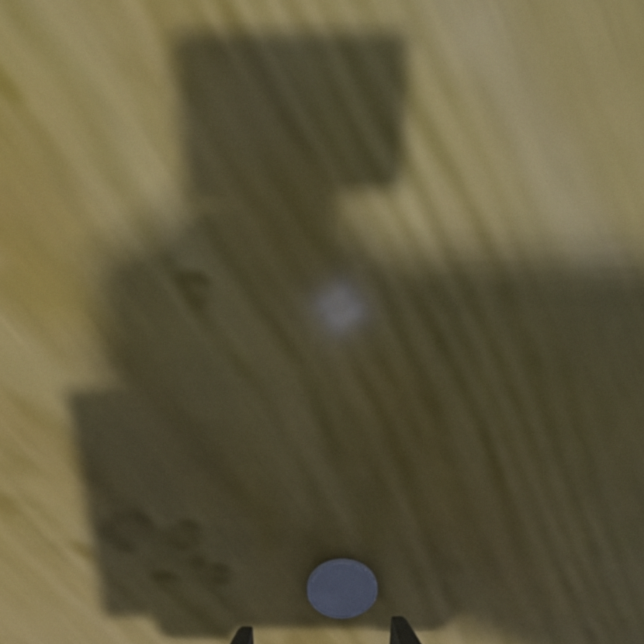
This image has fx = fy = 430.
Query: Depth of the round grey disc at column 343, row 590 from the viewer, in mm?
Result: Looks like 120 millimetres.
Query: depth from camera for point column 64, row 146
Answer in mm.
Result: The depth is 89 millimetres.
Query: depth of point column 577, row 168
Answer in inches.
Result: About 3.6 inches.
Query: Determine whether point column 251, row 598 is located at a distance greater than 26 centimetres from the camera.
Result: Nope
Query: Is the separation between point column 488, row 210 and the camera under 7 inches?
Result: Yep
